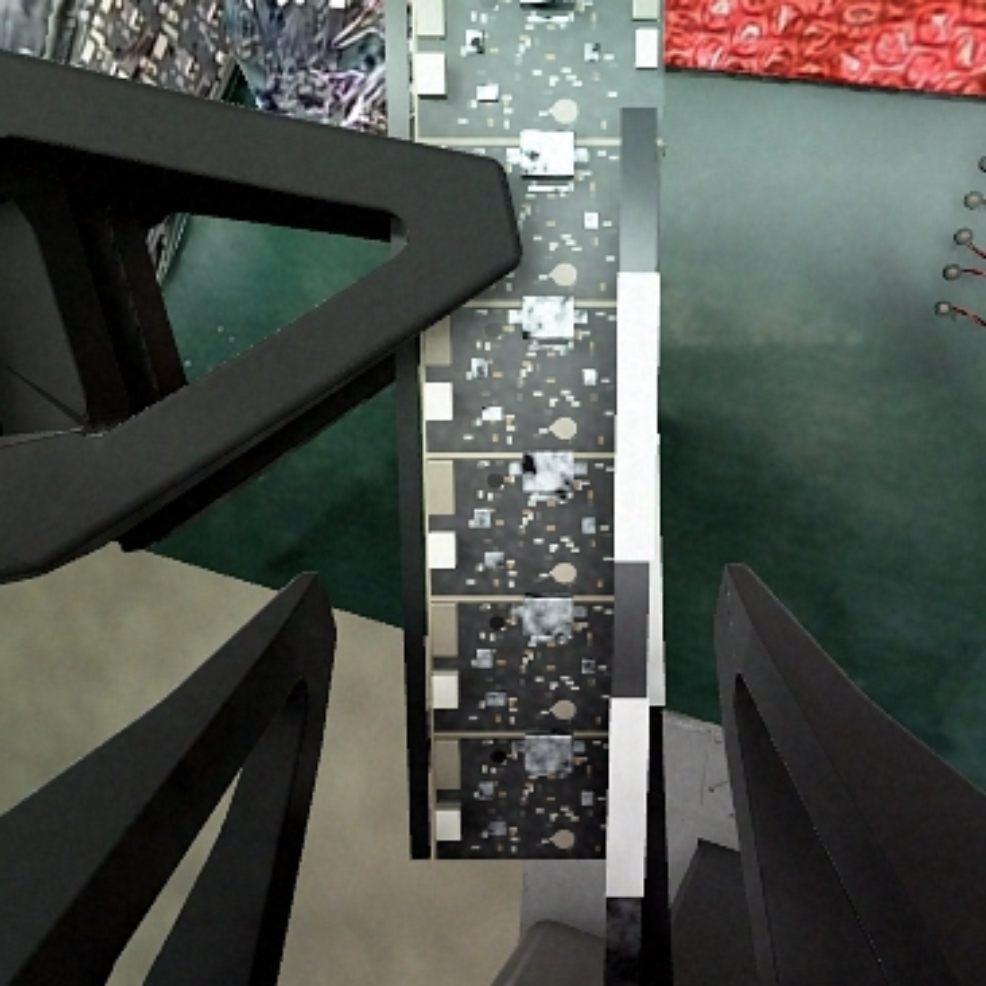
Would the surface at <893, 171> remain out ahead of the end effector after it moves 9.4 centimeters forward?
A: Yes
B: No
Answer:
A: Yes
How far are you from the surface at <356, 47>? Measure from the fingertips.
A: 52.6 centimeters
B: 24.6 centimeters
Answer:
B: 24.6 centimeters
How big is the sideways gap from the hand to the surface at <9, 165>, and which way?
A: 6.2 centimeters to the right
B: 6.2 centimeters to the left
Answer:
B: 6.2 centimeters to the left
left/right distance from the fingertips to the surface at <893, 171>
A: 10.2 centimeters to the left
B: 10.2 centimeters to the right
Answer:
B: 10.2 centimeters to the right
If the end effector travels 1 centimeter straight along where it's pointed, does it stop short of the surface at <9, 165>?
A: Yes
B: No
Answer:
A: Yes
